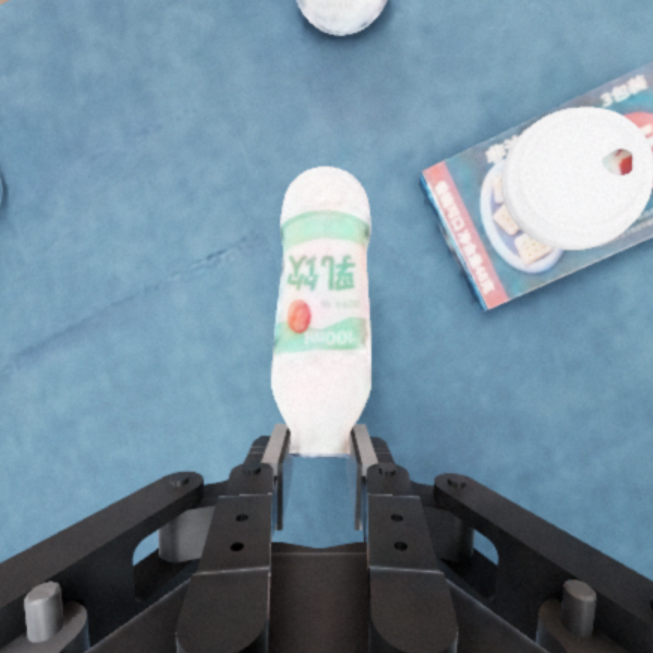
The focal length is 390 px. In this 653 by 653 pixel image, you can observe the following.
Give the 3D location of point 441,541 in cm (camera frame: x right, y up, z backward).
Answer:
(3.1, -5.8, -10.2)

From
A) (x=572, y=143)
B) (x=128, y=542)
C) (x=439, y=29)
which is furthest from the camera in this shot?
(x=439, y=29)

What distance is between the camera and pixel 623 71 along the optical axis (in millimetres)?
252

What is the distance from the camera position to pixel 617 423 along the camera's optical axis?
24.0 centimetres

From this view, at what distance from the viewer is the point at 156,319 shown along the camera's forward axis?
28.3cm

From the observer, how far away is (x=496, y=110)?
10.26 inches

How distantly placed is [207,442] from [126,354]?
0.283ft

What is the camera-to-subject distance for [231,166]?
0.283 m

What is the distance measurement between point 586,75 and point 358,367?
0.261 metres

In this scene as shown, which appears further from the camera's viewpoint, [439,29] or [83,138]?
[83,138]

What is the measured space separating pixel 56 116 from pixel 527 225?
0.340 metres

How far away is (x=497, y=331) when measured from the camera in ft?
0.828

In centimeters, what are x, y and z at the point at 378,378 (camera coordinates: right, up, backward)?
(3.5, -3.6, -26.1)

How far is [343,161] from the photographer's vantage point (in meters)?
0.272

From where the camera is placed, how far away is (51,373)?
29.2 cm

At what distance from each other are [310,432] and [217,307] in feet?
0.546

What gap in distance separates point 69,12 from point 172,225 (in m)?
0.182

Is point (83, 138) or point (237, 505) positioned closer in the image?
point (237, 505)

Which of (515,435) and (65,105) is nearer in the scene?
(515,435)

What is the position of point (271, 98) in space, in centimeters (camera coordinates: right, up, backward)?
(-3.8, 15.8, -28.1)

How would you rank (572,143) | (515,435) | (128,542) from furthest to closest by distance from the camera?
(515,435) > (572,143) > (128,542)

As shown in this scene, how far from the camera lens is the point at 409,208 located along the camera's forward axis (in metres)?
0.264

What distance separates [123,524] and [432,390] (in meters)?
0.205
